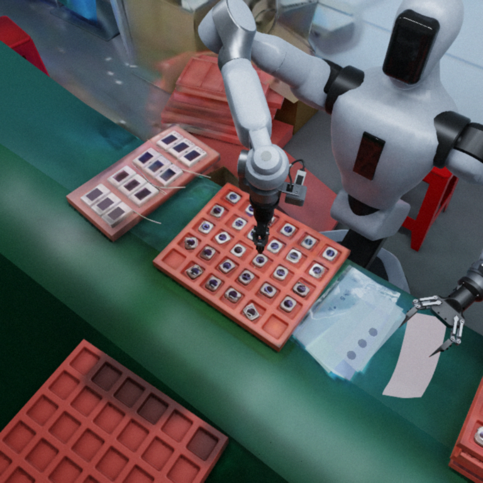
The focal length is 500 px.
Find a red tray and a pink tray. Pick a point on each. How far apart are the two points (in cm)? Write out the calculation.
Red tray: at (175, 259), depth ≈ 153.7 cm
Pink tray: at (119, 209), depth ≈ 160.4 cm
Offset in the image plane ≈ 24.7 cm
Depth offset = 160.4 - 153.7 = 6.7 cm
Straight-line distance = sqrt(offset in the image plane^2 + depth offset^2) = sqrt(24.7^2 + 6.7^2) = 25.6 cm
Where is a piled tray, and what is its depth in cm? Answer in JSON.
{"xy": [217, 105], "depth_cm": 270.3}
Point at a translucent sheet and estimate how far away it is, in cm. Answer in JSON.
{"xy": [318, 318], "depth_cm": 144.2}
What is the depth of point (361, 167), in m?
1.327
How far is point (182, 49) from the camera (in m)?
2.797
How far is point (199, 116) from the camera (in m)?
2.751
